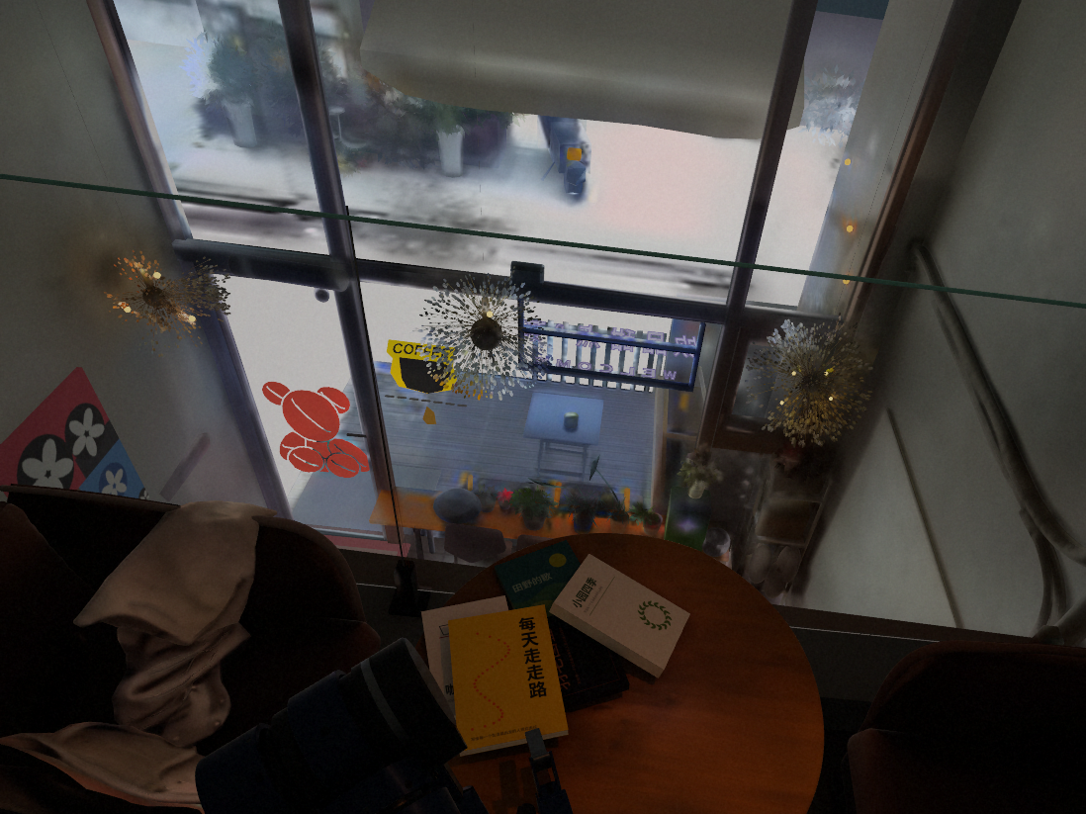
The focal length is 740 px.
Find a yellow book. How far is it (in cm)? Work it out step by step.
Position in the image: (491, 657)
Edge pixels: (454, 688), (556, 669)
Span in pixels = √((556 − 454)² + (688 − 669)²) = 104 px
Real span ≈ 16.3 cm
Depth = focal length × real span / span in pixels = 740 × 16.3 / 104 = 116.0 cm
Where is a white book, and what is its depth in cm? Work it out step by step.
Position in the image: (649, 630)
Edge pixels: (568, 582), (675, 646)
Span in pixels = √((675 − 568)² + (646 − 582)²) = 125 px
Real span ≈ 21.6 cm
Depth = focal length × real span / span in pixels = 740 × 21.6 / 125 = 127.9 cm
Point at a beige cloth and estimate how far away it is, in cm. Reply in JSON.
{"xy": [168, 679], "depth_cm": 142.0}
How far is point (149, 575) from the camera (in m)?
1.413
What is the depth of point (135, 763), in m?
1.217
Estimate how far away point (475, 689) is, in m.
1.162
